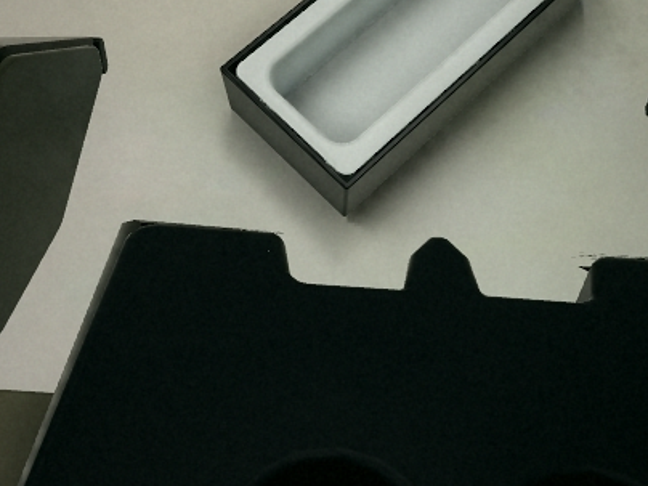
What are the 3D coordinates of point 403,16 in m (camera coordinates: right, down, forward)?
(0.024, -0.066, 0.205)

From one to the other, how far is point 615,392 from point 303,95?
175 mm

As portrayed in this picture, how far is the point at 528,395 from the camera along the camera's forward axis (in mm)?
29

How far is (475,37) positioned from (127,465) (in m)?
0.175

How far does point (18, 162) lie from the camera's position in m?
0.089

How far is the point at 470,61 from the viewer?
18.0 centimetres

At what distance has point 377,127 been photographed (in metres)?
0.175

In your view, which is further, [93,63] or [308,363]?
[93,63]

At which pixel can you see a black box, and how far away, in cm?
[456,8], 20.6 cm

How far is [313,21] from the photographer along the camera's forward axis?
0.603 ft

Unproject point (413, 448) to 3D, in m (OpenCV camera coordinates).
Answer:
(0.004, 0.008, 0.027)

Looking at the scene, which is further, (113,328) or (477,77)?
(477,77)

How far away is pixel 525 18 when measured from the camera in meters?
0.185

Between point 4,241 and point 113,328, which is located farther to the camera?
point 4,241

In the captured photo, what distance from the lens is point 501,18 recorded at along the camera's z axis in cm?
18.4

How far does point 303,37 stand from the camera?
18.3 centimetres
